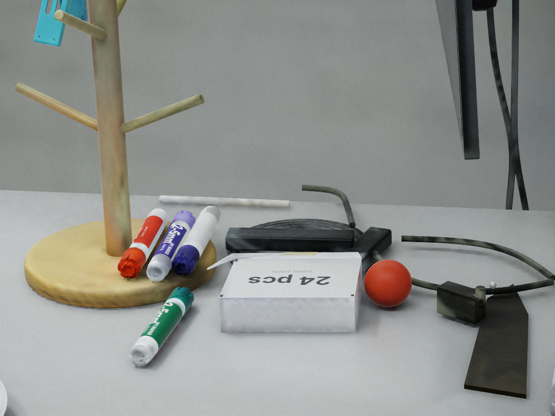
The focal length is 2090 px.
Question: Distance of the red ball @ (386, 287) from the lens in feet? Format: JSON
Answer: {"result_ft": 5.7}

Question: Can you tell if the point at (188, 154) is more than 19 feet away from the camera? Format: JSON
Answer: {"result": false}

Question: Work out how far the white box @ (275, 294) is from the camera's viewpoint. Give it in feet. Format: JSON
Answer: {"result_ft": 5.6}

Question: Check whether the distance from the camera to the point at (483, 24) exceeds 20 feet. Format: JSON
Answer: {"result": false}

